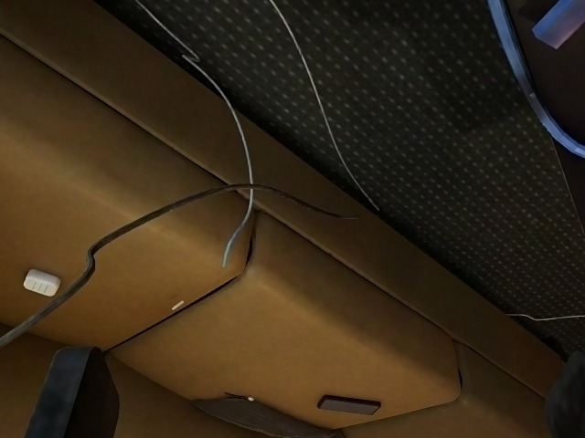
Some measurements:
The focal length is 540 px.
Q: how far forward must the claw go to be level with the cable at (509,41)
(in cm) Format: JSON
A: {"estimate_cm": 16.2}
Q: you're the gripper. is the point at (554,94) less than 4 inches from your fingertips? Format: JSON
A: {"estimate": false}
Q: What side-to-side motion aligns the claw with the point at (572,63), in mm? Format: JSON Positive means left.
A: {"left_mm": -123}
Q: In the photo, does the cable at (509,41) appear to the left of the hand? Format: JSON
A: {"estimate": false}
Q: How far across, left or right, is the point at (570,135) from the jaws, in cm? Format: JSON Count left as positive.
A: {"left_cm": -13.7}
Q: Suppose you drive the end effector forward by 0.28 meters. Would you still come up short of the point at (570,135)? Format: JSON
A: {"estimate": false}
